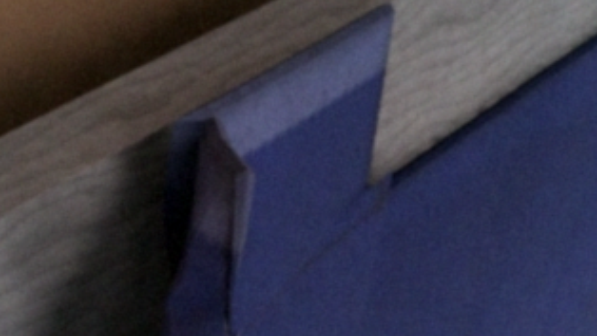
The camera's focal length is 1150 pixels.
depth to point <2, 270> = 0.203 metres
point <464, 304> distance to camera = 0.390 metres
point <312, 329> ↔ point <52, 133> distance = 0.105 metres
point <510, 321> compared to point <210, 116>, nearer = point <210, 116>
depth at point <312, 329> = 0.297 metres
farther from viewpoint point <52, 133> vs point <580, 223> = point <580, 223>
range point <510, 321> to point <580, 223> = 0.049 metres
